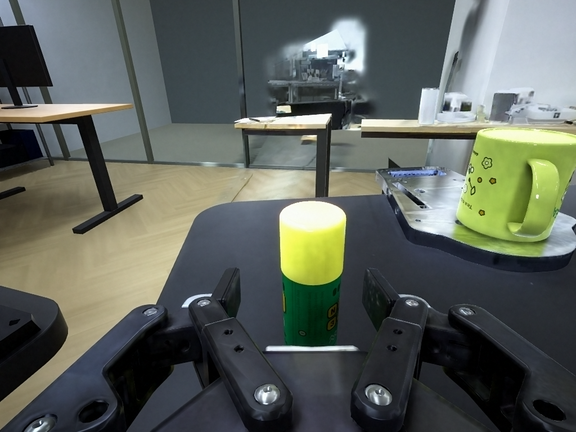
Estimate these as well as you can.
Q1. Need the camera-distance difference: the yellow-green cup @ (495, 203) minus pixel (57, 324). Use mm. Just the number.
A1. 71

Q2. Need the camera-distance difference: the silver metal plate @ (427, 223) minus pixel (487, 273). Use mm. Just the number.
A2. 53

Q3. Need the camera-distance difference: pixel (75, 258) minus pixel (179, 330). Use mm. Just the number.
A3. 1548

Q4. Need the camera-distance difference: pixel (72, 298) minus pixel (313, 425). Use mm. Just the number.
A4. 1287

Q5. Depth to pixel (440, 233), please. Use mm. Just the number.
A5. 309

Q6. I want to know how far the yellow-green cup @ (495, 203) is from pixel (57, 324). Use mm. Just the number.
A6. 386

